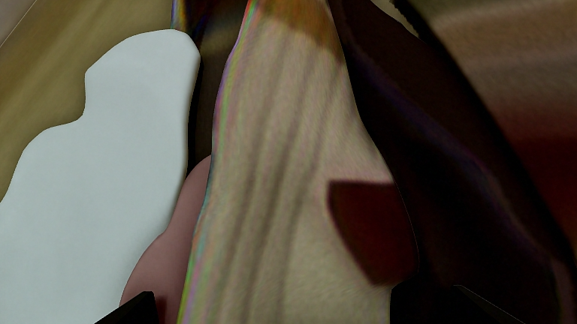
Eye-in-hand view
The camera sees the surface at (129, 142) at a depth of 5.6in.
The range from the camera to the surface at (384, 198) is 4.6in.
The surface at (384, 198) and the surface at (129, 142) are 4.0in apart.
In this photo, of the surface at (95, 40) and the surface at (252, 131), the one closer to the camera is the surface at (252, 131).
